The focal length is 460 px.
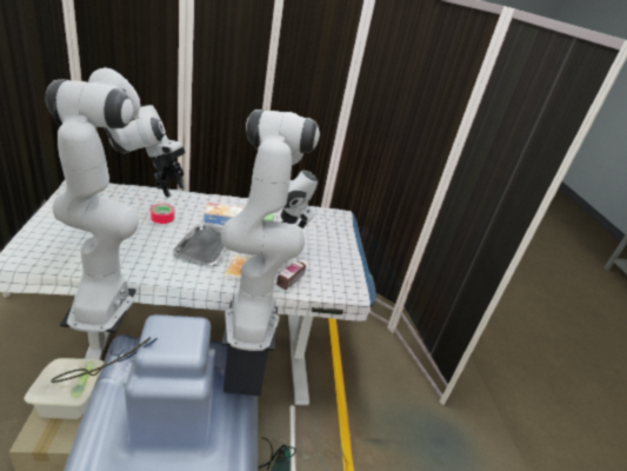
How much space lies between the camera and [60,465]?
1657 mm

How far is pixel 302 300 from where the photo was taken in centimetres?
170.6

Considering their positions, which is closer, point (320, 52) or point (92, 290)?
point (92, 290)

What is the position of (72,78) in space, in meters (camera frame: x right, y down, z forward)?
(-1.177, -0.766, 2.213)

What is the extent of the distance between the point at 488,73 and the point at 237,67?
1.242 meters

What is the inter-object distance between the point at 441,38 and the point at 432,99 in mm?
256

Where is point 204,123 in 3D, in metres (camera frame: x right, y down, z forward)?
(-0.585, -0.600, 2.433)

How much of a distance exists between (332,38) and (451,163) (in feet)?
2.759

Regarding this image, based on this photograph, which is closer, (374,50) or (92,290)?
(92,290)

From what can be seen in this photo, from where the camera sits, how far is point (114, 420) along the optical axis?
1.557 metres

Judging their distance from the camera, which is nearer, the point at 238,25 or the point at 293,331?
the point at 238,25

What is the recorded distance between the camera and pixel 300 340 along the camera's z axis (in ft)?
7.552

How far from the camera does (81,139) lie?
1.147 metres

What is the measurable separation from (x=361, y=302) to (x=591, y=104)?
102.9cm

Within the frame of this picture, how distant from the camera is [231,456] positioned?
4.996 feet

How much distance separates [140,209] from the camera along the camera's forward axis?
2018mm

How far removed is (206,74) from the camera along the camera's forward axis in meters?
2.297
